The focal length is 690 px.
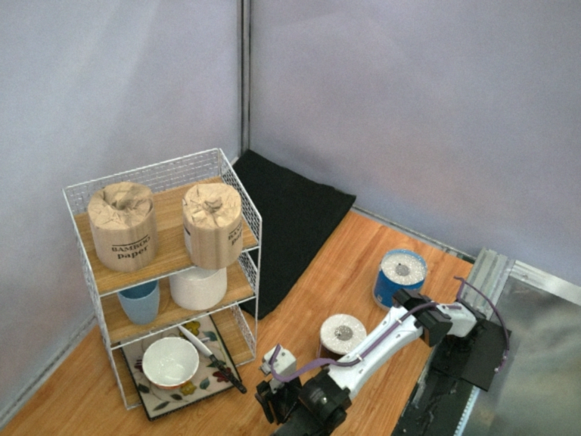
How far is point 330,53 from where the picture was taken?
165.4 centimetres

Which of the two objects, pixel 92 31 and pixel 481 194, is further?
pixel 481 194

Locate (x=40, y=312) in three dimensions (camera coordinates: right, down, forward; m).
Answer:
(-0.527, 0.200, 1.449)

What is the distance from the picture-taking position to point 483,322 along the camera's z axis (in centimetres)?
151.1

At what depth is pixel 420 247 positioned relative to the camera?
1805 millimetres

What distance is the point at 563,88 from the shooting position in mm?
1414

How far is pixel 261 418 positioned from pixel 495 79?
2.891 ft

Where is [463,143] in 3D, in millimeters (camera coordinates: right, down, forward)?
(410, -177, 1632)

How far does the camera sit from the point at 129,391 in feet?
4.839

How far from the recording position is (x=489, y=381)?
1543mm

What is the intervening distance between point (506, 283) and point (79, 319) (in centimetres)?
104.8

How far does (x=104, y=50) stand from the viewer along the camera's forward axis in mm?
1286

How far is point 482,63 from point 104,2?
78.1cm

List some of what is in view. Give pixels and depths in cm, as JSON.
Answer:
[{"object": "bowl", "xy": [175, 353], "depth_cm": 151.0}, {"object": "wire shelf", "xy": [160, 269], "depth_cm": 119.5}, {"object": "knife", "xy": [196, 343], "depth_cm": 153.4}]

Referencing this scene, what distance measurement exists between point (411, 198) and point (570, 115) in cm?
49.9

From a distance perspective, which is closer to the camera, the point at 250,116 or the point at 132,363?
the point at 132,363

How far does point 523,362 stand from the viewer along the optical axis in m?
1.586

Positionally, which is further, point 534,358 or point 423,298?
point 534,358
